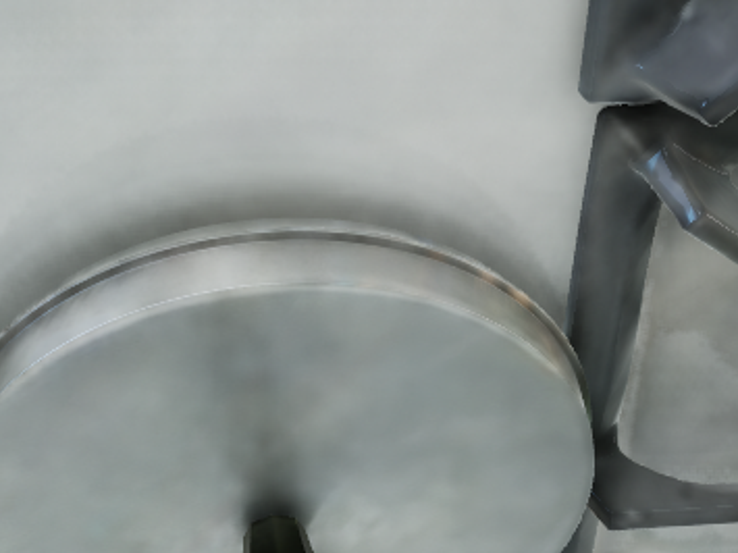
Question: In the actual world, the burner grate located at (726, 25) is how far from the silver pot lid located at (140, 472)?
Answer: 15.3 centimetres

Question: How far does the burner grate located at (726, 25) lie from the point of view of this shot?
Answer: 27.3 centimetres

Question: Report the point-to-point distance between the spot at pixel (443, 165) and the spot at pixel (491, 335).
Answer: 3.7 centimetres

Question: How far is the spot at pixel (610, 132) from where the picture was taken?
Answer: 30.0 centimetres

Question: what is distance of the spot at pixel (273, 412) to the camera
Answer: 30.6 centimetres

